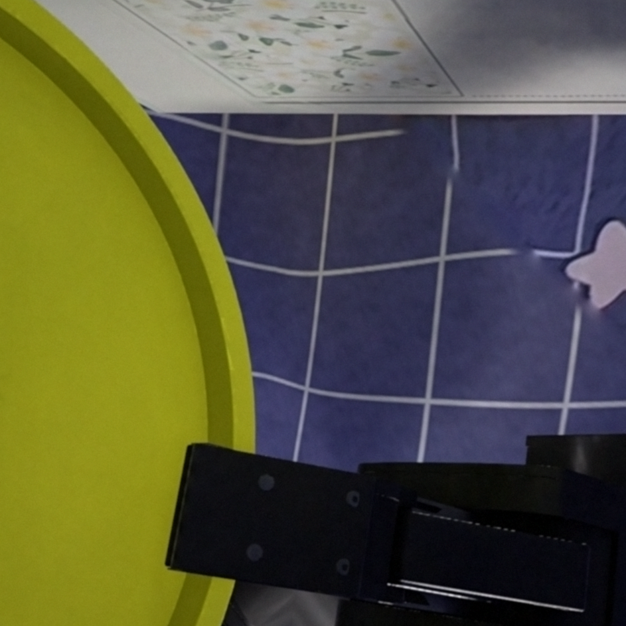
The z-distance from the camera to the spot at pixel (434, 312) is 30.1 inches.
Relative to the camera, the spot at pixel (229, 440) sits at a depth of 8.9 inches.
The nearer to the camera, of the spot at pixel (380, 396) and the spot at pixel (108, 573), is the spot at pixel (108, 573).
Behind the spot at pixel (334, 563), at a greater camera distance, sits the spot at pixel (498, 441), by 20.6 inches.
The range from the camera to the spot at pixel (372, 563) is 8.6 inches.
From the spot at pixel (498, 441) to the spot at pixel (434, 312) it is 4.3 inches.
